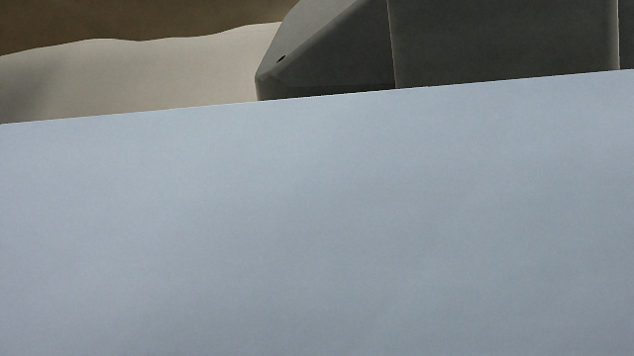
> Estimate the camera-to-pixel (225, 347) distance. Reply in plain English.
It's roughly 0.476 m from the lens.
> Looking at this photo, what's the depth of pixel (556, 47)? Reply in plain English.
Its depth is about 1.043 m.
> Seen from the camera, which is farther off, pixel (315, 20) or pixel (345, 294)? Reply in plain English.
Pixel (315, 20) lies farther out.
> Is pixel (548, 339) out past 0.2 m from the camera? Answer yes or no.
Yes
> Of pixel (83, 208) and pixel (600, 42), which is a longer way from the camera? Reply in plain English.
Looks like pixel (600, 42).
